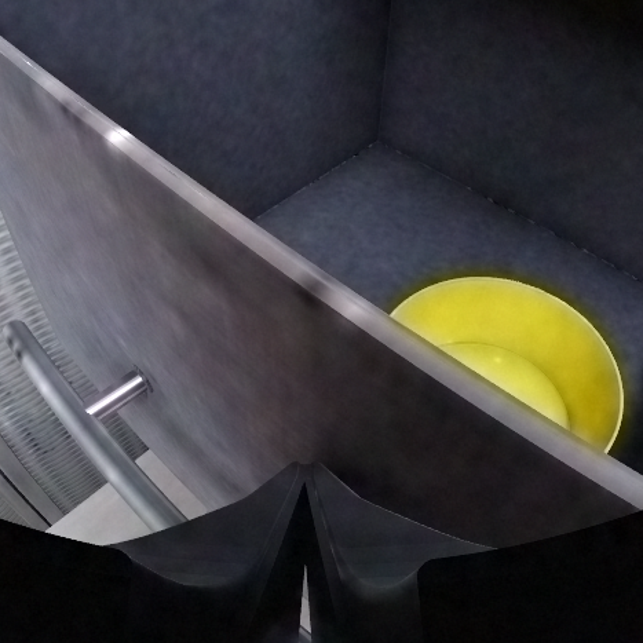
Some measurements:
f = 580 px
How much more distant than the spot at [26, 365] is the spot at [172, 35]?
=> About 61 mm.
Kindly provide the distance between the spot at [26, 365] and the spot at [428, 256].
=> About 250 mm.
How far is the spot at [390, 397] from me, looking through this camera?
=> About 75 mm.
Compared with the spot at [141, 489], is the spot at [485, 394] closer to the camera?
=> Yes.
